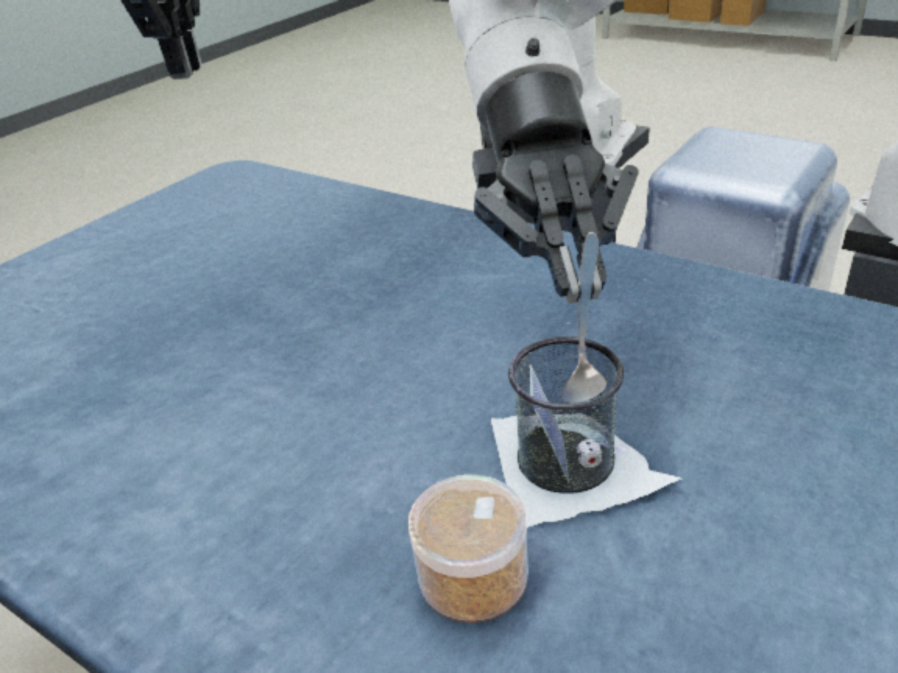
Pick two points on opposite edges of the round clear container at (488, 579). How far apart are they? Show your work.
Actual size ≈ 7.6 cm
Edge pixels: (421, 590), (528, 573)
Size in the image = √((528 - 421)² + (590 - 573)²) = 108 px
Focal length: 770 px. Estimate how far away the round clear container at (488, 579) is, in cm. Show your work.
Distance = focal length · actual size / size in the image = 770 · 7.6 / 108 = 54.2 cm
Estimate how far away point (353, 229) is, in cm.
103.4
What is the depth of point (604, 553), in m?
0.577
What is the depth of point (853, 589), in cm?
53.6
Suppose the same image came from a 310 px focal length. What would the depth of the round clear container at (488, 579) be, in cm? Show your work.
Distance = focal length · actual size / size in the image = 310 · 7.6 / 108 = 21.8 cm
